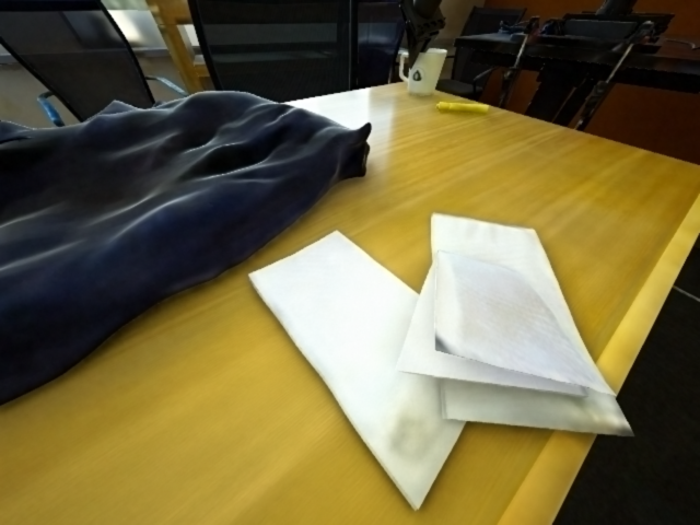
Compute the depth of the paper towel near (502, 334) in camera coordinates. approx. 12.8 centimeters
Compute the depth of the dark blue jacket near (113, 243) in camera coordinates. approx. 17.1 centimeters
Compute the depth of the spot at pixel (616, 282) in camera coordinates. approx. 20.9 centimeters
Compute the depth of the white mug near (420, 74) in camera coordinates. approx. 56.9 centimeters
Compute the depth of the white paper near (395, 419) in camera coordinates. approx. 13.2 centimeters
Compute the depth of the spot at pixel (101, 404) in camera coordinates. approx. 14.2 centimeters
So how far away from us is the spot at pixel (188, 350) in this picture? approx. 16.4 centimeters
